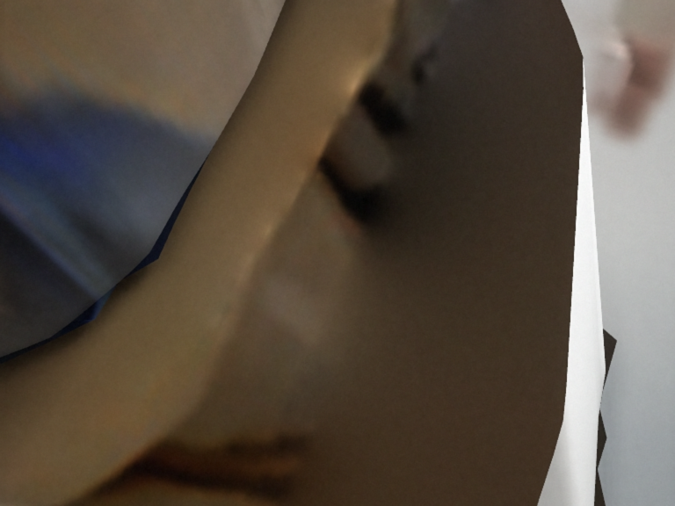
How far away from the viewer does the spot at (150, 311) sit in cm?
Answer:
48.1
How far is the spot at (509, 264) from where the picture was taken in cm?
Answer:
48.6
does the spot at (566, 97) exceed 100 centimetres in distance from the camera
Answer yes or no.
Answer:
No.
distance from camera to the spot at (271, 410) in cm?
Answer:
47.6
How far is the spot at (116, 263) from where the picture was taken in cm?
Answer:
46.7
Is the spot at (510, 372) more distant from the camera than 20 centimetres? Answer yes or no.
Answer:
Yes.
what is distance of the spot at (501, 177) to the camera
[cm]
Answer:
49.2
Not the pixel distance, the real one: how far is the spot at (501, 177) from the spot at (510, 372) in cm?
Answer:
4.5
